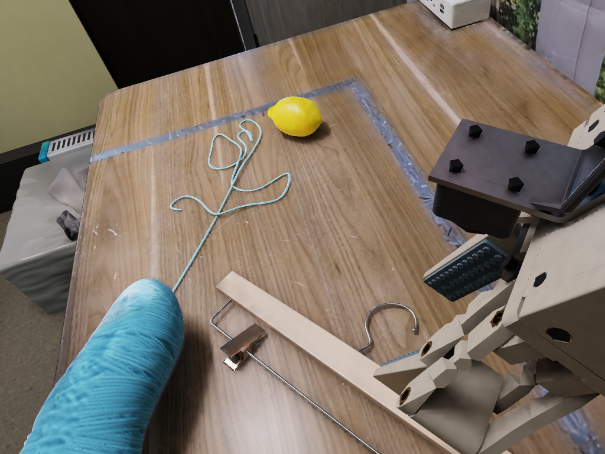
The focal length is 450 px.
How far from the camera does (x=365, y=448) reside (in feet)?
1.276

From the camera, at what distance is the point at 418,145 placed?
0.627 metres

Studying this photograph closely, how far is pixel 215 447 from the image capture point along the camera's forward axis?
0.414m

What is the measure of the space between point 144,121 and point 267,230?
0.385 meters

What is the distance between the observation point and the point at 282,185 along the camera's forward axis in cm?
62.8

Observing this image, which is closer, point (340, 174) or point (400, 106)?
point (340, 174)

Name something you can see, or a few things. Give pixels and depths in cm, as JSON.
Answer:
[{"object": "yellow lemon", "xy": [298, 119], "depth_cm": 64.9}, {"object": "blue yarn", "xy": [118, 389], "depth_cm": 36.2}, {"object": "loose yarn", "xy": [247, 131], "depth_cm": 72.3}, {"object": "wooden hanger bar", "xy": [348, 372], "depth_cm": 42.2}]

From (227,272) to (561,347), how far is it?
466 mm

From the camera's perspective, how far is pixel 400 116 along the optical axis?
678mm

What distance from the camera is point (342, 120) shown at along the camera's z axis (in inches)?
27.51

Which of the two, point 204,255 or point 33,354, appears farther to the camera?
point 33,354

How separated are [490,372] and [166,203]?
0.567 m

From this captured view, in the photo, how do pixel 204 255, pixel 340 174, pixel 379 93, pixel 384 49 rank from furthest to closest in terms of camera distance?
pixel 384 49, pixel 379 93, pixel 340 174, pixel 204 255

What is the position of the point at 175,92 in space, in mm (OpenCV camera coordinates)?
(-239, -253, 857)

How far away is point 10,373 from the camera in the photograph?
1570 mm

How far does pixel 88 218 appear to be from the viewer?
26.14 inches

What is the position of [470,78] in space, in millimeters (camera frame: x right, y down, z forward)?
(260, -229, 704)

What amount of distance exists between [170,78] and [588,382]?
0.917 metres
